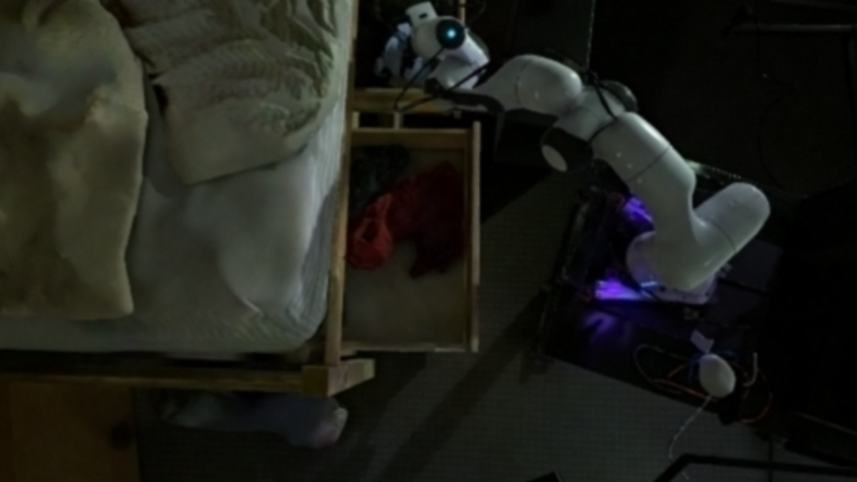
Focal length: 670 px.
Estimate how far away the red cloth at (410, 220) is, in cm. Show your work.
Physical size ≈ 31.7 cm
Endpoints: (352, 220), (464, 220)
Size in the image = 464 - 352 = 112 px
Depth = focal length · physical size / size in the image = 670 · 31.7 / 112 = 189.6 cm
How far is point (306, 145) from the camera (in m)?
1.315
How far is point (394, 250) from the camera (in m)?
1.903
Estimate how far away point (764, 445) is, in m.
2.367
